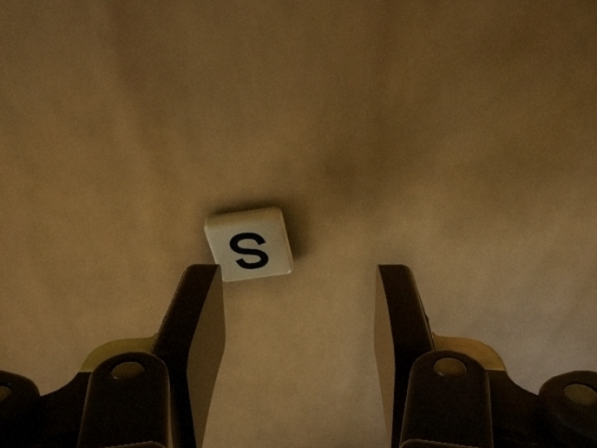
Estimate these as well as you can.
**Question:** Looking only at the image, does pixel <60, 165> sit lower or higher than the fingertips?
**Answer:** In the image, pixel <60, 165> appears higher than the fingertips.

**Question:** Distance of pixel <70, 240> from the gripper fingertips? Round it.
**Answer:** Measured at the fingertips, my distance to pixel <70, 240> is 0.06 m.

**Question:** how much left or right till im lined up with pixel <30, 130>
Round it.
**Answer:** Lining my fingers up with pixel <30, 130> takes a sideways move of 0.06 m to the left.

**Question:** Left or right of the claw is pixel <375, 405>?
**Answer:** Horizontally, pixel <375, 405> is offset from the gripper to the right.

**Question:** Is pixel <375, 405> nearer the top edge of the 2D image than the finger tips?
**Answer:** No.

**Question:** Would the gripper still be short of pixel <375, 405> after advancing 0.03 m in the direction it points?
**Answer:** Yes.

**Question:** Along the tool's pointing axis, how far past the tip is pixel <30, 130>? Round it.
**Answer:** Projected onto the approach axis, the distance from the fingertips to pixel <30, 130> comes to 0.01 m.

